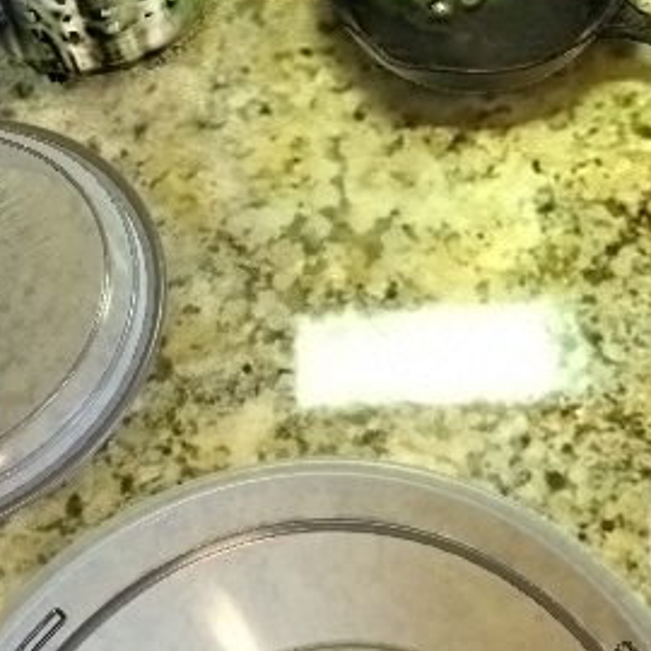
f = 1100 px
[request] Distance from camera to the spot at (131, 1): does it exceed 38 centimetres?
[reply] yes
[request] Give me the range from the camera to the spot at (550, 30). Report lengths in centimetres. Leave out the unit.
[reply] 56.0
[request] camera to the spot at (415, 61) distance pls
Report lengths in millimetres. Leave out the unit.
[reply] 556
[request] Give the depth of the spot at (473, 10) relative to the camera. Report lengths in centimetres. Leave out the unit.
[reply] 57.0
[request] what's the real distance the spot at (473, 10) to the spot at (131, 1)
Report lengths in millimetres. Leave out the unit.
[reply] 175
